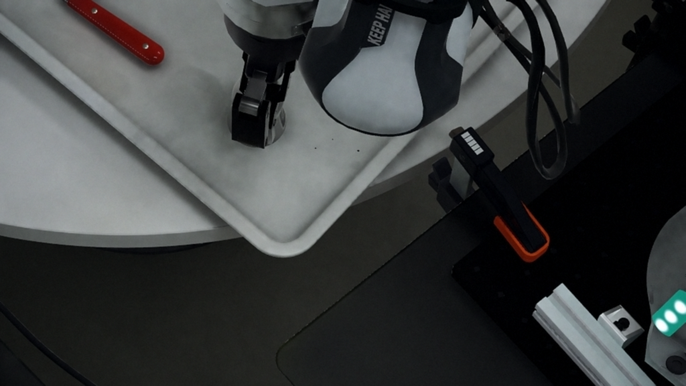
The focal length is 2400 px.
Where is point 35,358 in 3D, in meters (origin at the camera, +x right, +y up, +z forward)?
(-0.319, -0.172, 2.494)

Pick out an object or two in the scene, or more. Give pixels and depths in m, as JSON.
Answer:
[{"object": "red handled knife", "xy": [151, 53], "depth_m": 1.816}]

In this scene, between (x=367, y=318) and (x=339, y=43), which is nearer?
(x=339, y=43)

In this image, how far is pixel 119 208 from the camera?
5.856 feet

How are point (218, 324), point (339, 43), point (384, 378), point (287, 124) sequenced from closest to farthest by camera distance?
point (339, 43), point (384, 378), point (287, 124), point (218, 324)

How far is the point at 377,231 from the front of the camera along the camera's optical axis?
256.9cm

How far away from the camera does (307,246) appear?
5.746ft

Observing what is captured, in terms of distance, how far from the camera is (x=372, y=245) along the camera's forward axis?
2.563 meters

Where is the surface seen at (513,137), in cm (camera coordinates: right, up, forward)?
(18.6, 6.0, 261.9)

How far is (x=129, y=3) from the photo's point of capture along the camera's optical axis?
184.3 centimetres

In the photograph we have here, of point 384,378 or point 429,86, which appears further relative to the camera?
point 384,378

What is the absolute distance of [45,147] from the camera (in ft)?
5.906

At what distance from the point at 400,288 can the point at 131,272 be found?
0.866 meters

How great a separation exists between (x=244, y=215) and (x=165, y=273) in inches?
30.26

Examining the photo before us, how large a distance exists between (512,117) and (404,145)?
85.4 centimetres

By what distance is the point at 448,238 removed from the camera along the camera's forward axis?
172.7 centimetres

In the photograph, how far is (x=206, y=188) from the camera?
1764mm

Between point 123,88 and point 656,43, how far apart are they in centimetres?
40.7
